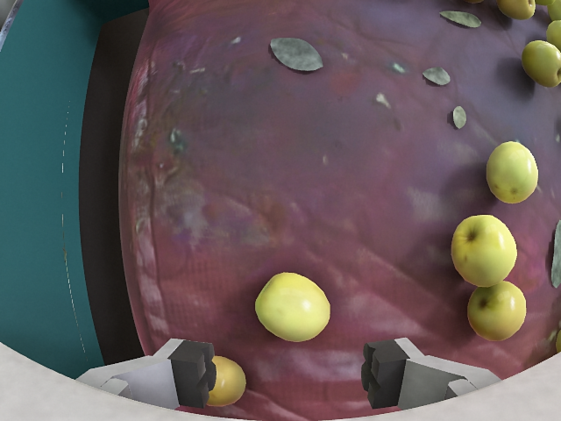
What distance separates the point at column 490, row 303 from the camera?
100 millimeters
Which of the leaf at column 451, row 16 and the point at column 528, row 153 is the camera farther from?
the leaf at column 451, row 16
Quick one: depth of the fruit at column 287, row 295?
106 millimeters
Report the depth value at the point at column 428, row 241.
131 millimeters
